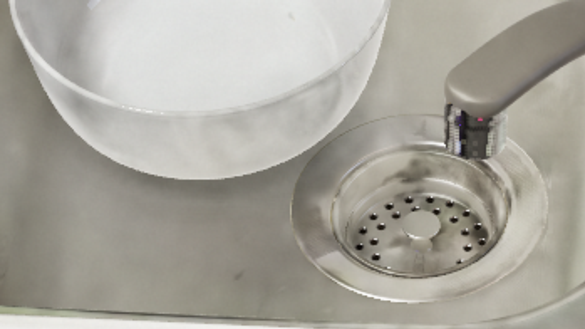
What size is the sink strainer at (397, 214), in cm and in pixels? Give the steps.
Actual size ~ 8.1 cm
Opposite edges: (331, 214), (505, 214)
Size in pixels = 505 - 331 = 174 px
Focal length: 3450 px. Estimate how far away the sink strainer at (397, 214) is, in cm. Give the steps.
Depth = focal length * actual size / size in pixels = 3450 * 8.1 / 174 = 160.6 cm
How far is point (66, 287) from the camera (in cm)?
156.6
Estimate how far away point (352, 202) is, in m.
1.619
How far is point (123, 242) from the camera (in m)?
1.584
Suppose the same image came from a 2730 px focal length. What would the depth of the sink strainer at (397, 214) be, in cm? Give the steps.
Depth = focal length * actual size / size in pixels = 2730 * 8.1 / 174 = 127.1 cm
